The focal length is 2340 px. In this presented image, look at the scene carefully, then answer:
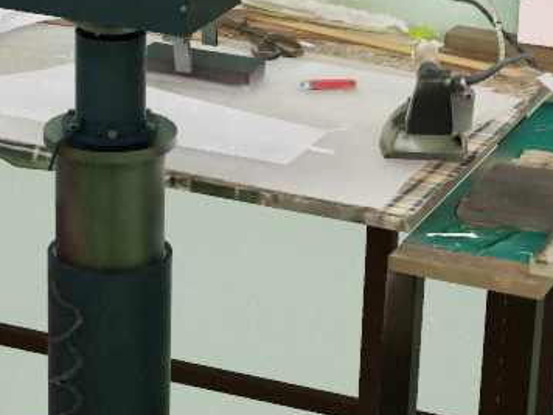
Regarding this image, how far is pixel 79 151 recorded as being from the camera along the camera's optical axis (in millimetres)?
2767

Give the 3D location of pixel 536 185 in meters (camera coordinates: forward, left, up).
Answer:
(3.132, -0.349, 0.029)

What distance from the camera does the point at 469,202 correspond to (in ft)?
10.078

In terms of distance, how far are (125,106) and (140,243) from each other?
17.1cm

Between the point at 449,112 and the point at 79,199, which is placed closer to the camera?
the point at 79,199

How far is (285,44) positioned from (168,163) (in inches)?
22.16

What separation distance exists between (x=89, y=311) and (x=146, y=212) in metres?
0.141

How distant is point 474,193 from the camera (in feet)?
10.184

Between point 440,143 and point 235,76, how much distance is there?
1.244 ft

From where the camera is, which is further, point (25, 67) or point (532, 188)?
point (25, 67)

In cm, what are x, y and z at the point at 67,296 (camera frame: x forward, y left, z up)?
(285.1, 25.4, -10.8)

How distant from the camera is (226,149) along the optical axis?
10.307 ft

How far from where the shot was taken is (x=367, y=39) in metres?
3.611

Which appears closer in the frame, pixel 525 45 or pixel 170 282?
pixel 170 282

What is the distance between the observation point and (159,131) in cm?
282.9

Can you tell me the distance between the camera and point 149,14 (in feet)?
8.755

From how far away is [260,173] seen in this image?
10.072 feet
